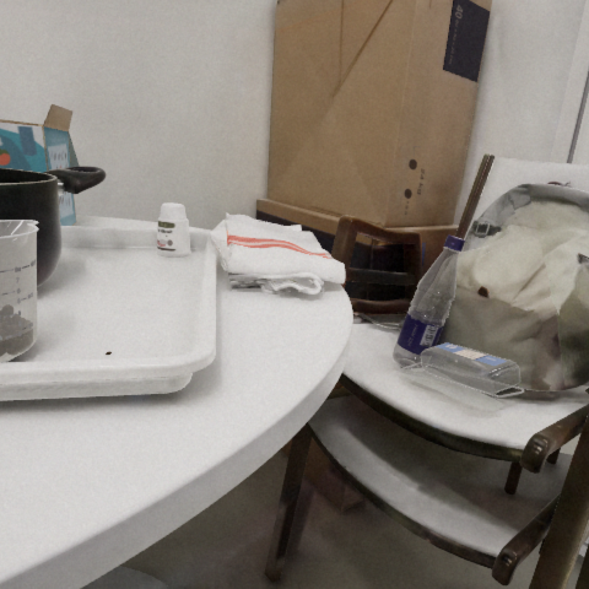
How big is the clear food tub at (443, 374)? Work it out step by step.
Physical size ≈ 15.3 cm
Edges: (421, 362), (523, 392)
Size in pixels = sqrt((523 - 421)^2 + (392 - 362)^2) = 106 px
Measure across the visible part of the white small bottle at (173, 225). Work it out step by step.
Physical size ≈ 7.2 cm
Edges: (173, 203), (173, 257)
Size in pixels = 257 - 203 = 54 px
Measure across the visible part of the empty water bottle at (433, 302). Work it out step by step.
Physical size ≈ 6.1 cm
Edges: (413, 295), (449, 309)
Size in pixels = sqrt((449 - 413)^2 + (309 - 295)^2) = 39 px
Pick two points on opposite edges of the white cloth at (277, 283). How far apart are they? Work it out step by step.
Physical size ≈ 10.3 cm
Edges: (230, 283), (322, 283)
Size in pixels = 322 - 230 = 92 px
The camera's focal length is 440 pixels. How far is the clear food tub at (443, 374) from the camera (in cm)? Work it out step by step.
Distance = focal length * physical size / size in pixels = 440 * 15.3 / 106 = 63.5 cm
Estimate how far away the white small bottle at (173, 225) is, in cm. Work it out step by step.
Distance = focal length * physical size / size in pixels = 440 * 7.2 / 54 = 58.7 cm
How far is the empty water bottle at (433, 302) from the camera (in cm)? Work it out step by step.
Distance = focal length * physical size / size in pixels = 440 * 6.1 / 39 = 68.8 cm
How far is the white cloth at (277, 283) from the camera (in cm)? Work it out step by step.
Distance = focal length * physical size / size in pixels = 440 * 10.3 / 92 = 49.3 cm
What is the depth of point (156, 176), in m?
1.181
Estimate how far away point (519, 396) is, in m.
0.751
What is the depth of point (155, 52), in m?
1.096
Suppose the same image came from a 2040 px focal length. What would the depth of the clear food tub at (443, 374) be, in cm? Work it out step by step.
Distance = focal length * physical size / size in pixels = 2040 * 15.3 / 106 = 294.5 cm
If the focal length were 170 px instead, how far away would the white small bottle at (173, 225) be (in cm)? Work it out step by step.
Distance = focal length * physical size / size in pixels = 170 * 7.2 / 54 = 22.7 cm
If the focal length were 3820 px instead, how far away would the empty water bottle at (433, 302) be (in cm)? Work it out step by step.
Distance = focal length * physical size / size in pixels = 3820 * 6.1 / 39 = 597.5 cm
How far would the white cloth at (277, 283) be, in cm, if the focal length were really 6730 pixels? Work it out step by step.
Distance = focal length * physical size / size in pixels = 6730 * 10.3 / 92 = 753.5 cm
